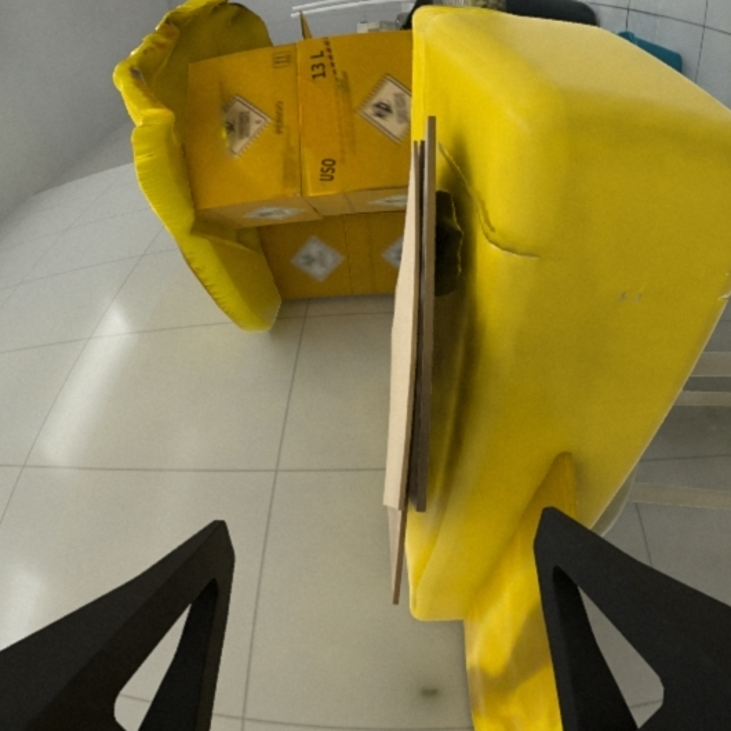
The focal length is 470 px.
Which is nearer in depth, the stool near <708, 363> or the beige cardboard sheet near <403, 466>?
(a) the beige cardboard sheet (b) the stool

(a)

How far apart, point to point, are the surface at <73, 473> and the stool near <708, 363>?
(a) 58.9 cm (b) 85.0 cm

(b)

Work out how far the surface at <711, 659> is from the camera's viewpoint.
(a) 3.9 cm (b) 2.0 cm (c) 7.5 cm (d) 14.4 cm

(a)

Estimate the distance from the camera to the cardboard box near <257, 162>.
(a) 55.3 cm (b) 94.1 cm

(a)

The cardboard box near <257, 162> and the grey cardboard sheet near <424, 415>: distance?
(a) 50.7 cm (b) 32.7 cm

(a)

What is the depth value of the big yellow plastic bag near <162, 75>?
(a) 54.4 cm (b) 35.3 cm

(a)

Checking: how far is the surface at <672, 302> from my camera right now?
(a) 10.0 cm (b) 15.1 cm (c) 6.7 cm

(b)

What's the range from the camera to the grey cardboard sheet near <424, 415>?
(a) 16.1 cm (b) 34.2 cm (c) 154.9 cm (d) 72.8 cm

(a)

